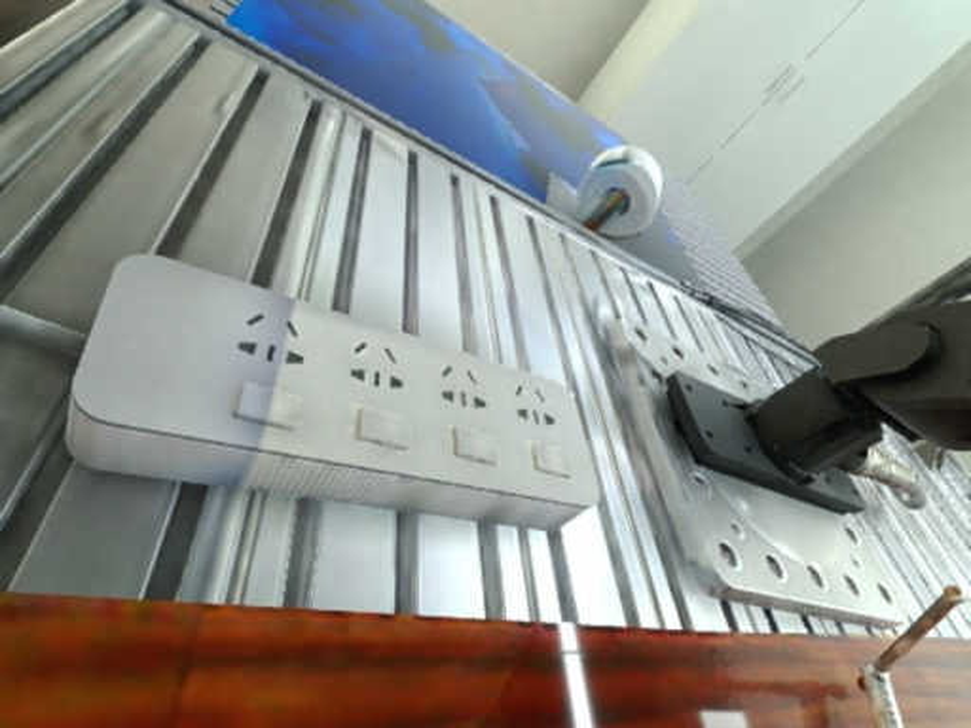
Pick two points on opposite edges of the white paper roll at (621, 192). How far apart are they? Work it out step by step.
Real size: about 11.2 cm
Edges: (588, 170), (655, 215)
Size in the image = sqrt((655 - 588)^2 + (215 - 170)^2) = 81 px
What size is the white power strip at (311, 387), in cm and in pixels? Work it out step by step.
Real size: about 20.6 cm
Edges: (81, 356), (581, 425)
Size in the image = sqrt((581 - 81)^2 + (425 - 356)^2) = 505 px
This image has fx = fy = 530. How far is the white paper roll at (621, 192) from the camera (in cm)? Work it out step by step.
Depth = focal length * real size / size in the image = 530 * 11.2 / 81 = 73.3 cm
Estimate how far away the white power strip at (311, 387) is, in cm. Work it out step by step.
Depth = focal length * real size / size in the image = 530 * 20.6 / 505 = 21.6 cm
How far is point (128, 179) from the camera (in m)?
0.246
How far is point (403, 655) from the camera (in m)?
0.182
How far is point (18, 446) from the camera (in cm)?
15.8
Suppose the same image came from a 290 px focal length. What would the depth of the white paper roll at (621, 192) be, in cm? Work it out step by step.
Depth = focal length * real size / size in the image = 290 * 11.2 / 81 = 40.1 cm
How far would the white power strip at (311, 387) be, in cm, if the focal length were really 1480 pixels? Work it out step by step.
Depth = focal length * real size / size in the image = 1480 * 20.6 / 505 = 60.4 cm
